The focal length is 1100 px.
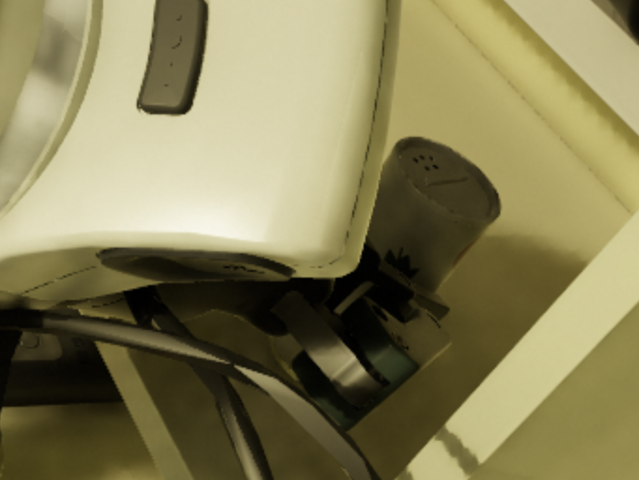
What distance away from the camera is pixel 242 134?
17.5 centimetres

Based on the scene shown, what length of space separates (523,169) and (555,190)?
0.021 meters

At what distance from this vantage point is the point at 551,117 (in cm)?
70.6

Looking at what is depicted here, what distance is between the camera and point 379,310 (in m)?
0.284

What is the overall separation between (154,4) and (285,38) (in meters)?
0.024

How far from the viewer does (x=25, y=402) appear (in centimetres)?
55.5

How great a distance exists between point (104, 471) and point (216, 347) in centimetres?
38.3

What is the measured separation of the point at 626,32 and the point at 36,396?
40.8 cm

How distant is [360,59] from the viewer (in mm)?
177

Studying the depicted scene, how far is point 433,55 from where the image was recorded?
27.38 inches

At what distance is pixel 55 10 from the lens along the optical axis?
175mm

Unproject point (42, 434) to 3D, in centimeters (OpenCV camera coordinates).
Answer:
(-14.3, 10.0, 55.5)

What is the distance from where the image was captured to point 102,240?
0.581 feet

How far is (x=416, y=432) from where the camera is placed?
406mm

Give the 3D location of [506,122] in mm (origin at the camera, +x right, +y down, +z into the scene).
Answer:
(112, -70, 672)

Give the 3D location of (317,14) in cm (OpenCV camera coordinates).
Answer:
(0.0, -3.6, 17.7)

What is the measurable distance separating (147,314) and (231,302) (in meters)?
0.041
